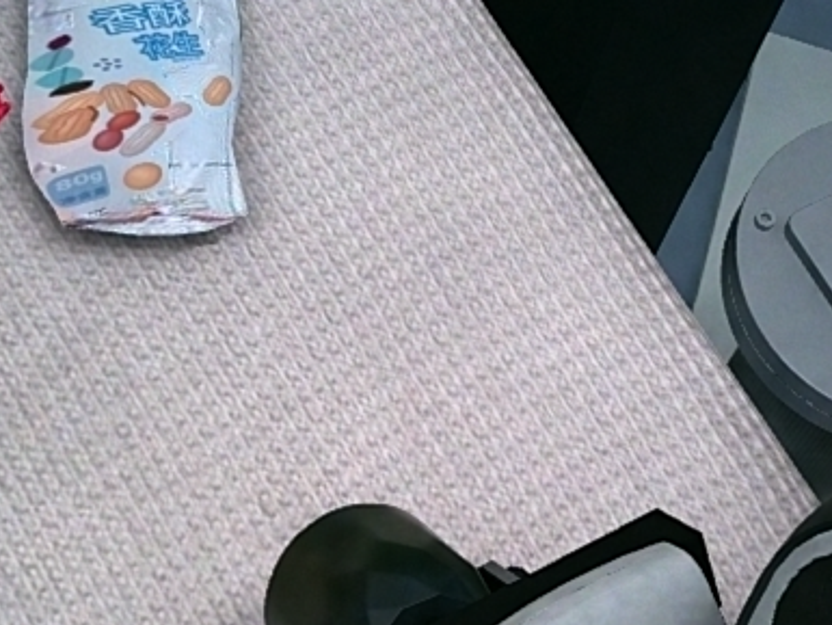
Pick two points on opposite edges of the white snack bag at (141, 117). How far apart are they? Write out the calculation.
True span ≈ 9.4 cm
Opposite edges: (22, 117), (235, 117)
Apparent span = 235 - 22 = 213 px
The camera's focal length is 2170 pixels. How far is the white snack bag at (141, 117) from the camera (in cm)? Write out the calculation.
Depth = focal length × true span / apparent span = 2170 × 9.4 / 213 = 95.8 cm
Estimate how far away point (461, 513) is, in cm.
94.9
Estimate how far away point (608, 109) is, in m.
1.304
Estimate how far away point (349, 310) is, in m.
0.976
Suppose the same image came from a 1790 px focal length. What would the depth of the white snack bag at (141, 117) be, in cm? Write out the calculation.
Depth = focal length × true span / apparent span = 1790 × 9.4 / 213 = 79.0 cm
